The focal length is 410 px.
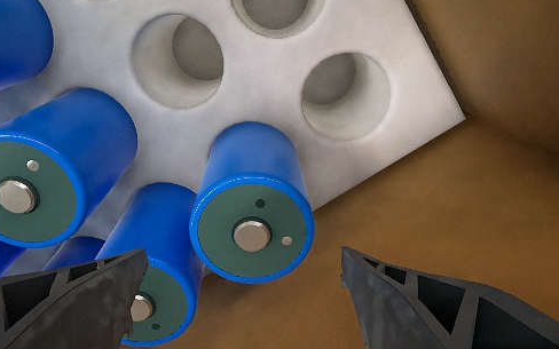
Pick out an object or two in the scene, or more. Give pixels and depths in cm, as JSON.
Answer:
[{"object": "blue cylindrical battery", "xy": [244, 173], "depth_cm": 12.3}]

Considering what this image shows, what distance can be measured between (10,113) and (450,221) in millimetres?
177

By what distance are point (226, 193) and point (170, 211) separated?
0.047 metres

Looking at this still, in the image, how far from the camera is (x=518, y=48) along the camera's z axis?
4.38 inches

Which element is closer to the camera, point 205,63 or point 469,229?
point 469,229

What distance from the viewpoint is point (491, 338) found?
0.062 meters

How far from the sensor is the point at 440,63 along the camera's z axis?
180mm

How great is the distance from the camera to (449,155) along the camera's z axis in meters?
0.166

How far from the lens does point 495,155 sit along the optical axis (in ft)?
0.486

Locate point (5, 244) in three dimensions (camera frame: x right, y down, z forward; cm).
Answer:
(-10.0, 2.5, 14.6)

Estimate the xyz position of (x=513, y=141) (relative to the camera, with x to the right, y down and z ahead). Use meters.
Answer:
(0.081, -0.011, 0.148)

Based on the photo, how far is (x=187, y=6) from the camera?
158mm

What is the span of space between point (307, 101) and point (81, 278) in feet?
0.656

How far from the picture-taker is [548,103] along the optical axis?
11.4cm

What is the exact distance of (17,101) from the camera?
0.169 meters

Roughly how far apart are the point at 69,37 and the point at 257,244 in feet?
0.367

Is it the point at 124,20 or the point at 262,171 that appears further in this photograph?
the point at 124,20

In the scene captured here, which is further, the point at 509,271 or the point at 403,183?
the point at 403,183
